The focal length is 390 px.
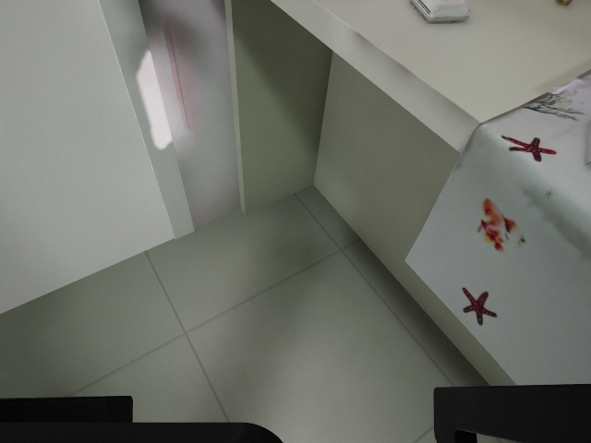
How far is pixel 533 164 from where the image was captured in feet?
0.924

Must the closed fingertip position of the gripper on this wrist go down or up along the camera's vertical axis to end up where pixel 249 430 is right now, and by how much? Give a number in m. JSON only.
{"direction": "up", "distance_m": 0.036}

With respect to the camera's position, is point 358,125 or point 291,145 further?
point 291,145

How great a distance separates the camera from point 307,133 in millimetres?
1417

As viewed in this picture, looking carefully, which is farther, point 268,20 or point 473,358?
point 473,358

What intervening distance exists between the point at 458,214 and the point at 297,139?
110.9 centimetres

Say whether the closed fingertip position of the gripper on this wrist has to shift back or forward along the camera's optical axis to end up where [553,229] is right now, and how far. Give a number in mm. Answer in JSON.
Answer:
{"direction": "forward", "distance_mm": 161}

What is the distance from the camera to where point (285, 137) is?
1.370 m

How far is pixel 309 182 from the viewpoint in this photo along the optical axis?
1.659 m

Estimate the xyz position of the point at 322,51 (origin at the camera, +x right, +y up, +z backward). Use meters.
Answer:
(0.083, 0.521, -1.181)

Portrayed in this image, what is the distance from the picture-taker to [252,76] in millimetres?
1102

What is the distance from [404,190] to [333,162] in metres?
0.363

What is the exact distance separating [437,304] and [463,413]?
4.185 feet

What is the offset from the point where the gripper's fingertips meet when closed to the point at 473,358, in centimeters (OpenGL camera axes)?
(56.9, -37.9, -111.5)

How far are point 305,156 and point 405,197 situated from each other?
1.562ft

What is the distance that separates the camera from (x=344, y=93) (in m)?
1.238

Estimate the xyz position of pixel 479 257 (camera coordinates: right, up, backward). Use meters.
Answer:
(0.166, -0.032, -0.348)

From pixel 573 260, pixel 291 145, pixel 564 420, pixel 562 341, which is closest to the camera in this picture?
pixel 564 420

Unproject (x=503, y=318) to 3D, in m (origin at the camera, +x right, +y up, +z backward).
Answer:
(0.190, -0.089, -0.352)

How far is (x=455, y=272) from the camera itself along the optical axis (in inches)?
15.22

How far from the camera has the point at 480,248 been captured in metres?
0.343

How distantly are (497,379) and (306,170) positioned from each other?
38.70 inches

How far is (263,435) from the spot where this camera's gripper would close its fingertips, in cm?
8.2

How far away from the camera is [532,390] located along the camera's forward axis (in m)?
0.069

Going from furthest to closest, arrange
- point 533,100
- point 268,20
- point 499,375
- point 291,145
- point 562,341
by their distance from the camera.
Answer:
point 291,145, point 499,375, point 268,20, point 533,100, point 562,341

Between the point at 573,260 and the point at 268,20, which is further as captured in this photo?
the point at 268,20

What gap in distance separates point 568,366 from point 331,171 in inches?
49.08
